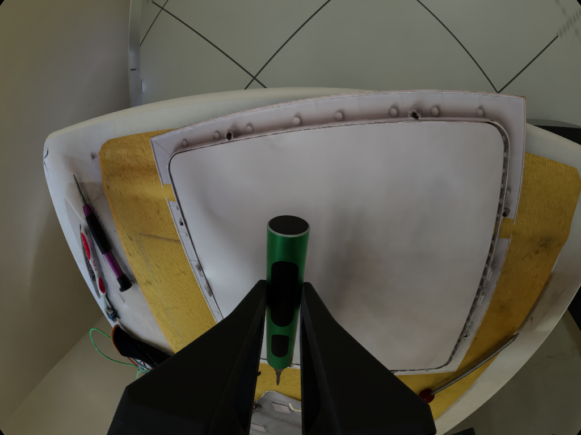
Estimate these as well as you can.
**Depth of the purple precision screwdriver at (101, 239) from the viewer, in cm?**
19.9 cm

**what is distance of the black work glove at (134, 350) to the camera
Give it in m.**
0.303 m

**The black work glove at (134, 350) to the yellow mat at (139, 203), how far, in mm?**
293 mm

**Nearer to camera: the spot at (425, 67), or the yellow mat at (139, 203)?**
The yellow mat at (139, 203)

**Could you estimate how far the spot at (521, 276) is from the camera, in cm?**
11.0 cm

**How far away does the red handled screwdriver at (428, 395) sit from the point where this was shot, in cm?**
17.0 cm

